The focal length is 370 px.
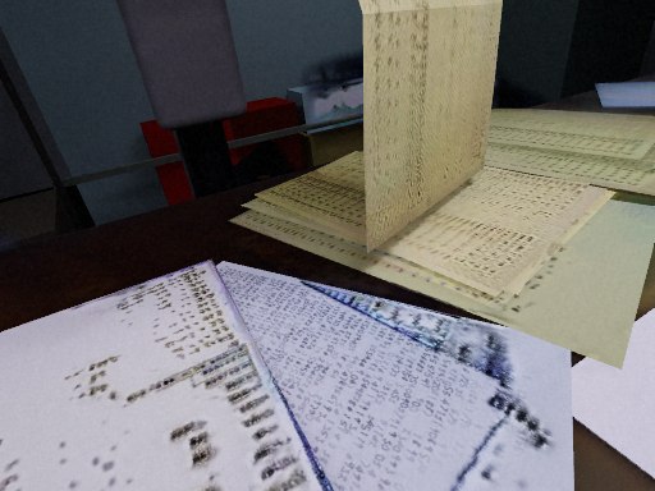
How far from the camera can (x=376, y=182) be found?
23.0 centimetres

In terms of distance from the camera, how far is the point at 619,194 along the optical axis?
0.33m

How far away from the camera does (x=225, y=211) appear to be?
392 mm

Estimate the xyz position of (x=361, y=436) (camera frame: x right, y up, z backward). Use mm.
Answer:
(15, -83, -161)

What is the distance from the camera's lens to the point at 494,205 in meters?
0.32

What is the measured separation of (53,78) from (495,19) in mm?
1914

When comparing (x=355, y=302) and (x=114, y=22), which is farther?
(x=114, y=22)

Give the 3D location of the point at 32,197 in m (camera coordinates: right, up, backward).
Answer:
(-0.966, 0.157, -1.223)

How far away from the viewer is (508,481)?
14.0 centimetres

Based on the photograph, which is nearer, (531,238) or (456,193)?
(531,238)

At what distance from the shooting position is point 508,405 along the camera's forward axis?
0.17 meters

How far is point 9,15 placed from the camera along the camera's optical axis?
1459 mm

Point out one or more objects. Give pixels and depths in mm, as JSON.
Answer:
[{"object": "cream form sheet", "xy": [420, 109], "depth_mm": 245}, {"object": "pale blue paper", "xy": [612, 99], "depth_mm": 607}, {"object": "white printed sheet", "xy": [495, 420], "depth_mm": 161}]

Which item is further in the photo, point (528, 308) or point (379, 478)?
point (528, 308)

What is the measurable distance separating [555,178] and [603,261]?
156 mm

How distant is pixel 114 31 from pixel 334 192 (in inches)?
70.15

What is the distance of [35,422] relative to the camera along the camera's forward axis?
0.18 metres

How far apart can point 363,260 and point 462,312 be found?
83 millimetres
